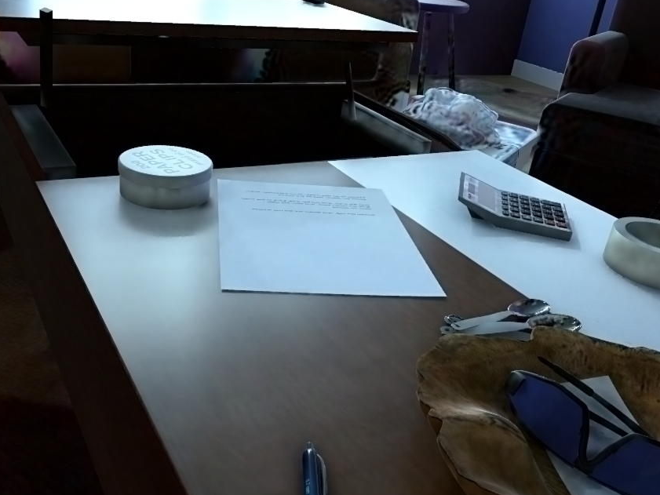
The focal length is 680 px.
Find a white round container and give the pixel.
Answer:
(175, 195)

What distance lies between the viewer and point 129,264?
64.0cm

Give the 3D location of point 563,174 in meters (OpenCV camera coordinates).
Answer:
(0.666, -0.208, 1.966)

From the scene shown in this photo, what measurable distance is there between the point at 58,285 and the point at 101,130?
560mm

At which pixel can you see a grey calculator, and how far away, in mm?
[494,206], 854 mm

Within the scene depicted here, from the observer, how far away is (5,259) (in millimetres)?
1417

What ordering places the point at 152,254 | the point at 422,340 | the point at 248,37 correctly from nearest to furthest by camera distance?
1. the point at 422,340
2. the point at 152,254
3. the point at 248,37

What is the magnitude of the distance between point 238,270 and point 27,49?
0.999 m

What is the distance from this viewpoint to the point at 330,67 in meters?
1.773

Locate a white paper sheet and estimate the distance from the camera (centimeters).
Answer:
(258, 239), 72.2 centimeters

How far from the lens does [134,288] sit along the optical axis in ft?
1.979

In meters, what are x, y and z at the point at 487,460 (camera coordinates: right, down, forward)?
(0.094, 0.127, 0.409)

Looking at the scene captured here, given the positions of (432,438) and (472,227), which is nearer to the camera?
(432,438)

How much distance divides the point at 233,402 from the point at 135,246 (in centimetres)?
25.4

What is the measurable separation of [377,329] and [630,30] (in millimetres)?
2066

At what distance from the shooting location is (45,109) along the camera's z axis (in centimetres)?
113.8

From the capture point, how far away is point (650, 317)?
0.685 metres

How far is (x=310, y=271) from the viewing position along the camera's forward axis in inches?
26.49

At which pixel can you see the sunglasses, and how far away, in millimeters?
(636,456), 422 millimeters

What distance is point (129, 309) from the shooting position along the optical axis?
571 mm

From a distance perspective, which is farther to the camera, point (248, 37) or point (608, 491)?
point (248, 37)
